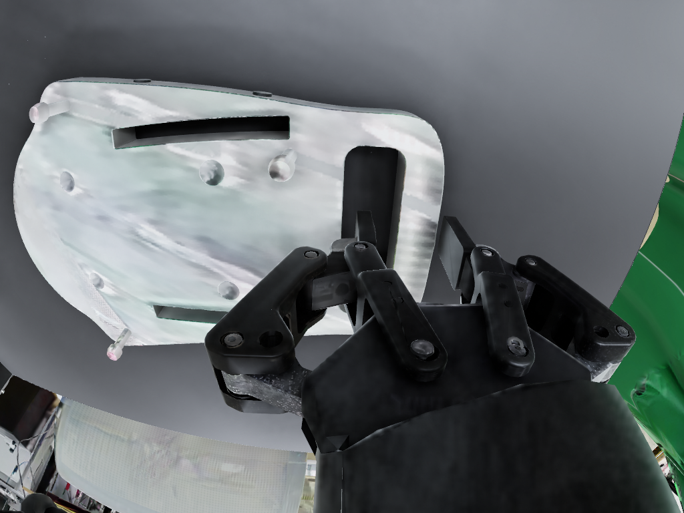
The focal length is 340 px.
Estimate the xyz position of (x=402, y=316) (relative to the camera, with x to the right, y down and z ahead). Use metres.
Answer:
(0.016, 0.015, 0.086)

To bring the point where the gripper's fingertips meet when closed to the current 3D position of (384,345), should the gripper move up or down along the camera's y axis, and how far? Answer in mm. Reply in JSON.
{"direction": "down", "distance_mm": 37}

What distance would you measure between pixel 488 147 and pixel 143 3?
20.4 centimetres

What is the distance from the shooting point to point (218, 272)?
0.179m

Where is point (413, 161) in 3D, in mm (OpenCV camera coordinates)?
(33, -43, 148)

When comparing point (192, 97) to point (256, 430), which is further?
point (256, 430)

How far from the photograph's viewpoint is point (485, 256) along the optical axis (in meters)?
0.124

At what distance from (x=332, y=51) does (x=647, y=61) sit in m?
0.202

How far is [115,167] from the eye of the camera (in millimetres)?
147

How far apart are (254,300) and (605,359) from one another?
0.114 metres

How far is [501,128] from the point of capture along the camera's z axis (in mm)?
159

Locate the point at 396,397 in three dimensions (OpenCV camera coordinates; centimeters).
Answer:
(1.2, 3.2, 7.1)

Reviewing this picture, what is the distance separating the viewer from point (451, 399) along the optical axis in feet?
0.232

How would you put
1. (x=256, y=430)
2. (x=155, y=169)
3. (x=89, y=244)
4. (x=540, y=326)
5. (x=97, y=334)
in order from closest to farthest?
(x=540, y=326) < (x=155, y=169) < (x=89, y=244) < (x=97, y=334) < (x=256, y=430)

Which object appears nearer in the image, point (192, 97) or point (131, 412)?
point (192, 97)

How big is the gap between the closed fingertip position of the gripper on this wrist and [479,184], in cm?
5.2

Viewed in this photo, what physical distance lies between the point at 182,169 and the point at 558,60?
20.7 centimetres

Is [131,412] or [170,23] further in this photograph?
[131,412]

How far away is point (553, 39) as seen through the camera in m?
0.130

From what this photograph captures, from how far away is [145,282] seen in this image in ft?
0.604

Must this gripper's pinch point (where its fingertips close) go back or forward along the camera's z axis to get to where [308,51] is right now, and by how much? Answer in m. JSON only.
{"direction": "back", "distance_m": 0.031}

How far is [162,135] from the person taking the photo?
0.161 m

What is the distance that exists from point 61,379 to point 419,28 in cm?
48.1

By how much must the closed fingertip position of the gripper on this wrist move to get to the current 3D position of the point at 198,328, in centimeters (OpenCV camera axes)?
(-12.5, 6.0, 2.9)

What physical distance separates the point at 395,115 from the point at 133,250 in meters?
0.160

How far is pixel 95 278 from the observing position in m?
0.187

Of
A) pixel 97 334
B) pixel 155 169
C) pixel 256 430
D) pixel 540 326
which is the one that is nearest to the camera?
pixel 540 326
